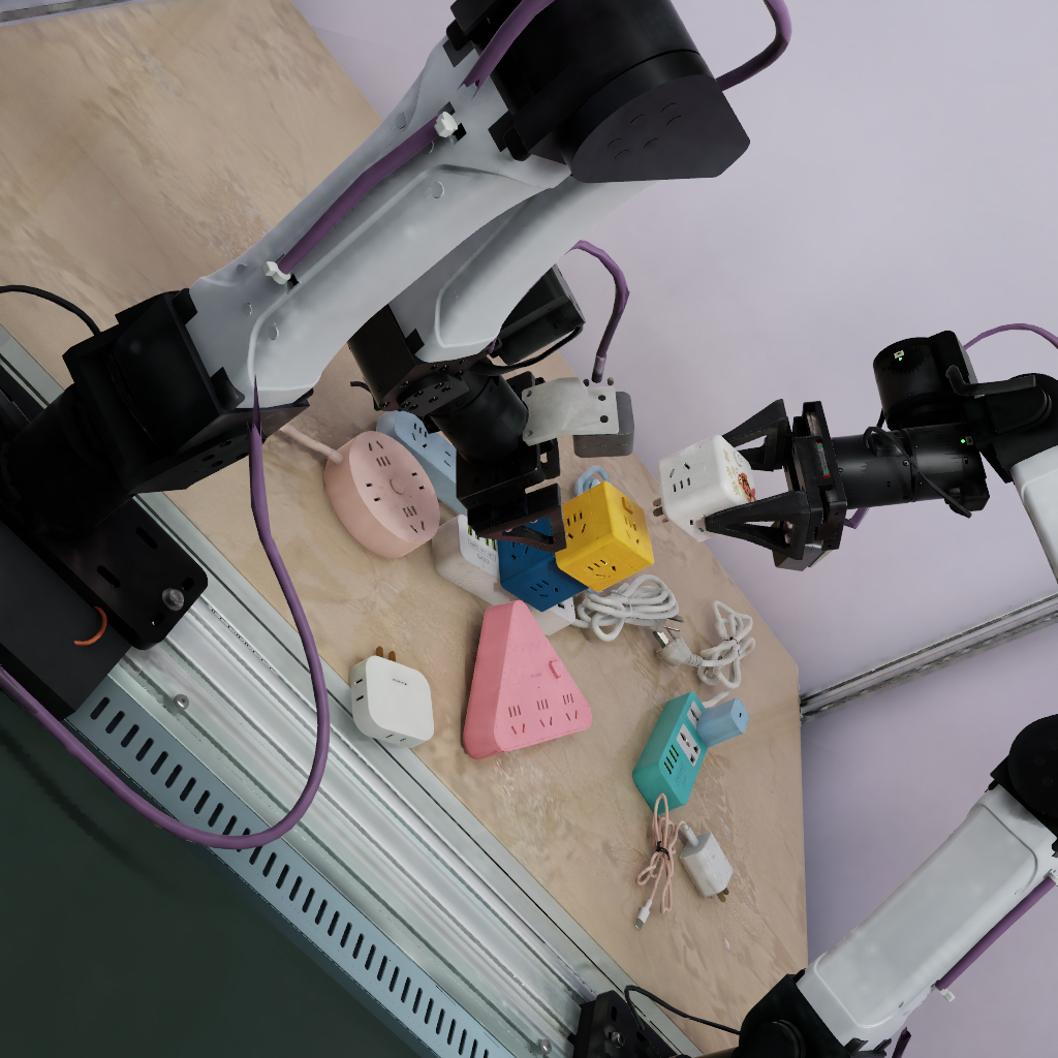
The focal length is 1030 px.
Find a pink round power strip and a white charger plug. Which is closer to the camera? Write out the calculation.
Pink round power strip: at (363, 473), depth ≈ 79.0 cm
White charger plug: at (705, 857), depth ≈ 95.0 cm
Comparison: 79.0 < 95.0
Closer to the camera: pink round power strip
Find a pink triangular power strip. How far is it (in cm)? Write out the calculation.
Location: (506, 695)
Edge pixels: (492, 605), (532, 744)
Size in the image = √((532 - 492)² + (744 - 605)²) = 145 px
True size ≈ 11.9 cm
Distance from the camera = focal length · true size / size in the image = 1030 · 11.9 / 145 = 84.5 cm
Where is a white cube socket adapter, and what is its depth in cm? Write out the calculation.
Location: (701, 484)
Edge pixels: (662, 522), (738, 452)
Size in the image = √((738 - 662)² + (522 - 452)²) = 103 px
True size ≈ 8.4 cm
Distance from the camera = focal length · true size / size in the image = 1030 · 8.4 / 103 = 84.0 cm
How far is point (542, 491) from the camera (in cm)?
72.7
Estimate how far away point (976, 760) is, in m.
1.252
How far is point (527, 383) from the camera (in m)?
0.755
